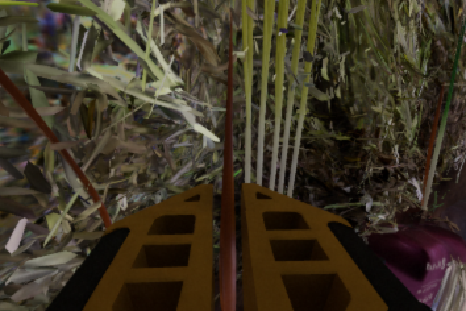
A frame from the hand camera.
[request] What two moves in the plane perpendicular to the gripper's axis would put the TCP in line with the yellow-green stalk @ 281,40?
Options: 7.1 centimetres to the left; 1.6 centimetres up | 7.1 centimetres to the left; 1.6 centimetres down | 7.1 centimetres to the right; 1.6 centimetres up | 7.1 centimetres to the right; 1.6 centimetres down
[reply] 7.1 centimetres to the right; 1.6 centimetres down
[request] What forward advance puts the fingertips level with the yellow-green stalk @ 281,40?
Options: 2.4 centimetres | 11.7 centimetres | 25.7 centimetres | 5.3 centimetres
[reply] 25.7 centimetres
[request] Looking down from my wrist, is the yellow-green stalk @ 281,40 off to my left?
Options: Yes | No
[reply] No
